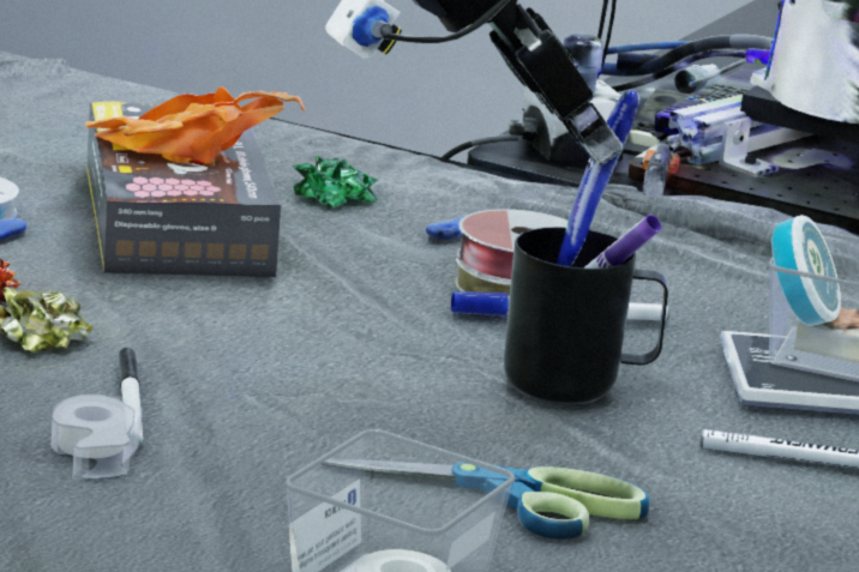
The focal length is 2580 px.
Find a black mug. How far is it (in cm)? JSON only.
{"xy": [570, 327], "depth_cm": 173.1}
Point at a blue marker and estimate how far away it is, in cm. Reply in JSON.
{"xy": [793, 453], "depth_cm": 170.2}
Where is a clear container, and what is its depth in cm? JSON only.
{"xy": [353, 506], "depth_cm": 139.7}
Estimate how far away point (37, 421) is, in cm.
165.2
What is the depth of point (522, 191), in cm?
219.0
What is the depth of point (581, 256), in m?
1.798
